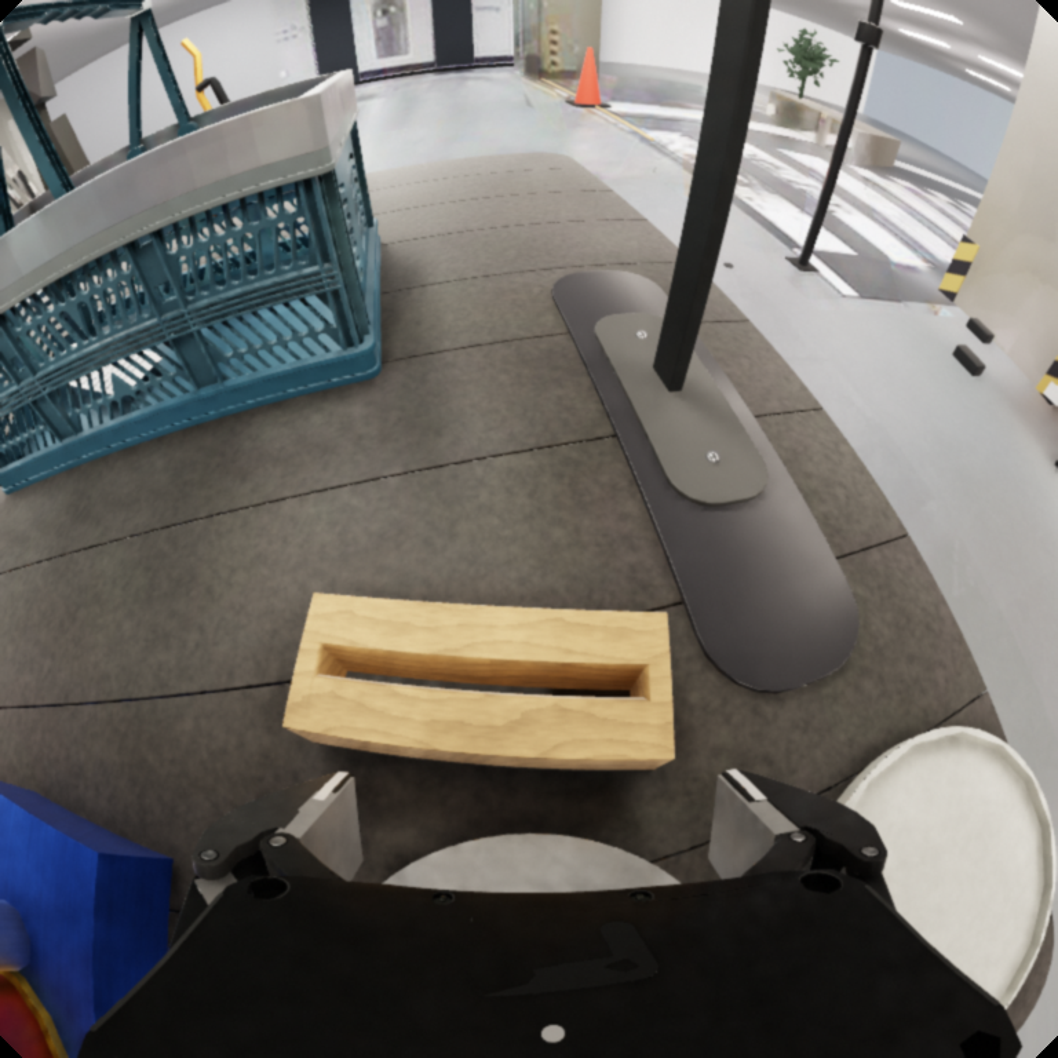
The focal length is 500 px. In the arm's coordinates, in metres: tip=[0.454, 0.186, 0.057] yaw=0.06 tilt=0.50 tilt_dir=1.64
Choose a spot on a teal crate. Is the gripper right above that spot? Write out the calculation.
Teal crate: pixel (331, 307)
Going straight down, the gripper lands at: (535, 801)
Gap right in the picture ≈ -0.094 m
Gap up in the picture ≈ 0.195 m
Picture right, in the arm's axes = (cos(yaw), sin(yaw)) = (cos(0.06), sin(0.06)) = (0.998, 0.060)
Picture up, in the arm's axes = (-sin(yaw), cos(yaw)) = (-0.060, 0.998)
Move = gap right × picture right + gap up × picture up = -0.094 × (0.998, 0.060) + 0.195 × (-0.060, 0.998) = (-0.106, 0.189) m
Goal = tip + move = (0.454, 0.186) + (-0.106, 0.189) = (0.348, 0.375) m
Distance to move = √((-0.106)² + 0.189²) = 0.217 m
Lined up (within 0.02 m)? 0.217 ≥ 0.02, so no
